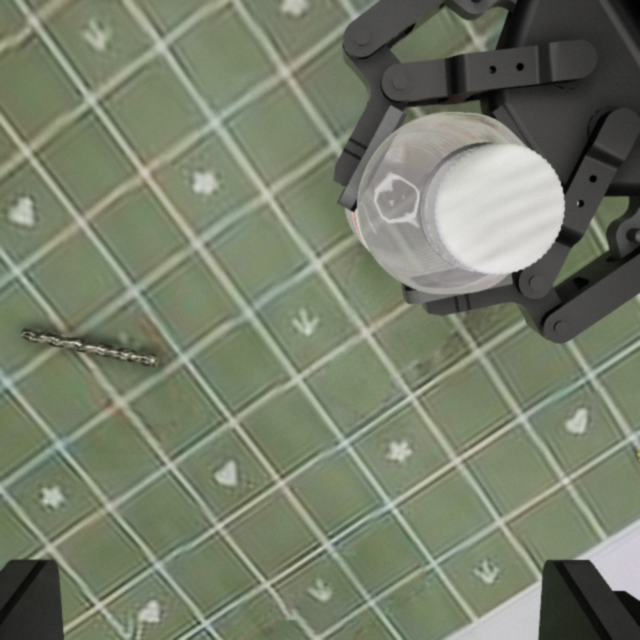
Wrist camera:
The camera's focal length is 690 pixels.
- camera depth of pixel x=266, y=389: 16.3 inches
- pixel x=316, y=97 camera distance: 15.1 inches
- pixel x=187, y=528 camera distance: 17.0 inches
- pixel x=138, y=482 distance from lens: 16.8 inches
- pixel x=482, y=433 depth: 16.5 inches
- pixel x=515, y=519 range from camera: 16.9 inches
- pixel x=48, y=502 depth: 16.9 inches
